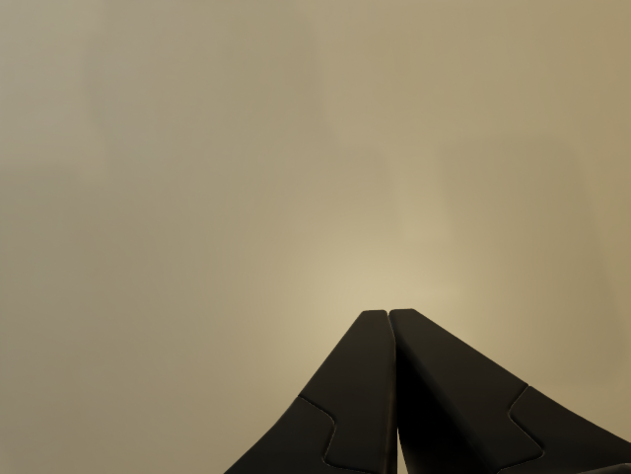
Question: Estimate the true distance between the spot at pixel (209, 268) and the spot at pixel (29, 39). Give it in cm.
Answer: 11.5 cm

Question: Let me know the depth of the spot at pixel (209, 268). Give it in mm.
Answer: 221 mm

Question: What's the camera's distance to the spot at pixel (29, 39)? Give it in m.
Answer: 0.255 m

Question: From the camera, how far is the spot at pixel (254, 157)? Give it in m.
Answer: 0.235 m

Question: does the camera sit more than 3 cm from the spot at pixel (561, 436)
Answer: yep

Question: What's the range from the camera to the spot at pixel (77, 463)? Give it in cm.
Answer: 20.2 cm

